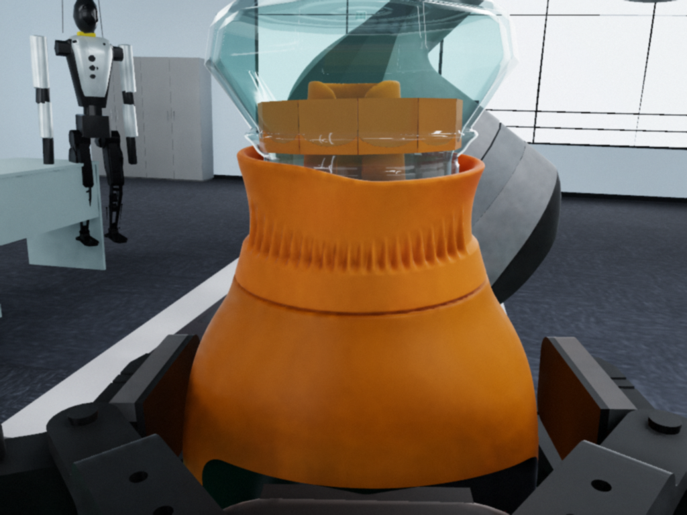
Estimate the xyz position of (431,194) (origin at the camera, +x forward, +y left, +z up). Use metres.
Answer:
(0.106, -0.016, 0.012)

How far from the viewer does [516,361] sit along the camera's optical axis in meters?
0.117

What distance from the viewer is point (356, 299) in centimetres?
10.4

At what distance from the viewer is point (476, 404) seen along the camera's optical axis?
0.352 feet

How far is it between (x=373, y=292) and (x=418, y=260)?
11mm

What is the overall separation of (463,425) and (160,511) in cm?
5.6

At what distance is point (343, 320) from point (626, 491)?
0.051m

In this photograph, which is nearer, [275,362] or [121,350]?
[275,362]

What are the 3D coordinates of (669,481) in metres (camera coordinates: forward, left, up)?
(0.078, -0.044, -0.030)

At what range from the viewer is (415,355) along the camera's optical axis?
4.13 inches

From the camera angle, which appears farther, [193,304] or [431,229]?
[193,304]

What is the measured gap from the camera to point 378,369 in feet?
0.340

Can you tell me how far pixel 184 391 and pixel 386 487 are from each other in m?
0.054

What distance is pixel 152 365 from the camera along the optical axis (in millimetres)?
126

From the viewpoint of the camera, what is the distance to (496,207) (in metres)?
0.323

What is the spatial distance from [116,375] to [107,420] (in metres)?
0.783

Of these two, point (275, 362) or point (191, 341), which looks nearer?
point (275, 362)

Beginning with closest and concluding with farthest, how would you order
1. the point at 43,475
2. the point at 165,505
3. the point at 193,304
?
1. the point at 165,505
2. the point at 43,475
3. the point at 193,304

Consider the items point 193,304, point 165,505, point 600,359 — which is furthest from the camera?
point 193,304

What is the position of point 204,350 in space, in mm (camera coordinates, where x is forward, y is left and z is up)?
(122, 29, -20)

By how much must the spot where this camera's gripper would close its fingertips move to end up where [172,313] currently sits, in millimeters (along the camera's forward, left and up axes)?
(917, 323, -76)

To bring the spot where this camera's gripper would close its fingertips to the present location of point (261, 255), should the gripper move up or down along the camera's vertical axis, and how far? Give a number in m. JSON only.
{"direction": "up", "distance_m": 0.027}

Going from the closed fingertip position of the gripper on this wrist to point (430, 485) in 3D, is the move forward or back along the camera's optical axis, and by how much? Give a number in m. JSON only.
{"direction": "back", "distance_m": 0.044}

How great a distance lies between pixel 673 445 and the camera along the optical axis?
0.093 m

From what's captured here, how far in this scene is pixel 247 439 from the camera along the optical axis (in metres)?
0.111

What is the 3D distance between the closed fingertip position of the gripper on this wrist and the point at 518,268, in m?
0.213
